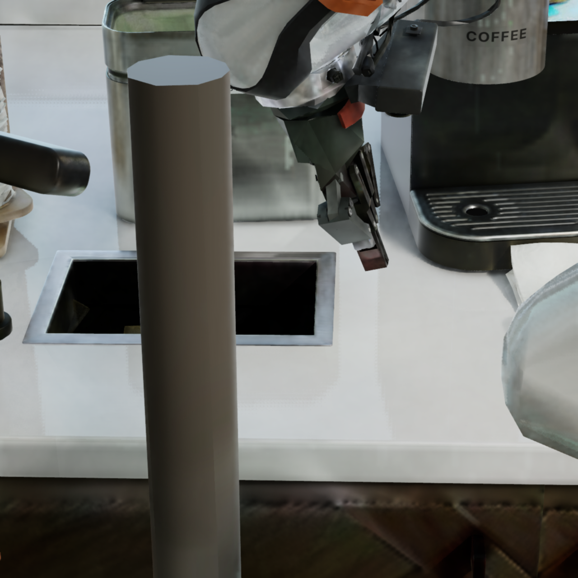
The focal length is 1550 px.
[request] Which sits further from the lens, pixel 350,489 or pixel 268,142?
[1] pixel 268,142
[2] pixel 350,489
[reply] 1
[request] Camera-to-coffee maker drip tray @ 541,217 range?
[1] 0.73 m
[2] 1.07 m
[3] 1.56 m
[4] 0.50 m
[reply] 3
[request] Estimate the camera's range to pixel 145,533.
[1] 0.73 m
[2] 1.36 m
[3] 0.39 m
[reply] 2
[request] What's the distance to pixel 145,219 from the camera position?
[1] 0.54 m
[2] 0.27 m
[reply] 1
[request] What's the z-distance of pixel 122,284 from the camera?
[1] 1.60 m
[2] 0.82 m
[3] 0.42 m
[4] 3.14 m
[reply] 1
